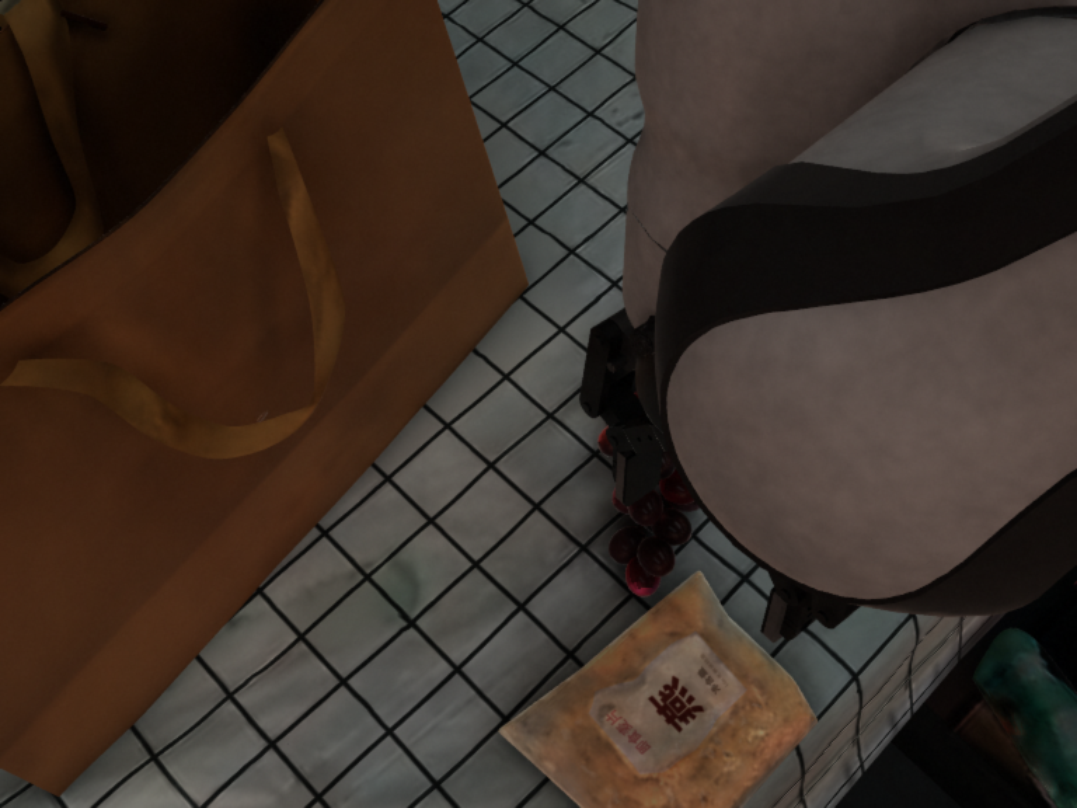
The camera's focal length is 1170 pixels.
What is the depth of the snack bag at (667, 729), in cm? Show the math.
Actual size ≈ 12.1 cm
Opposite edges: (576, 803), (765, 652)
Size in pixels = sqrt((765 - 576)^2 + (803 - 652)^2) = 242 px
Depth = focal length * actual size / size in pixels = 1170 * 12.1 / 242 = 58.5 cm
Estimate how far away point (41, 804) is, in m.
0.612
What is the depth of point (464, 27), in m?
0.891
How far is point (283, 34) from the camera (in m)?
0.653
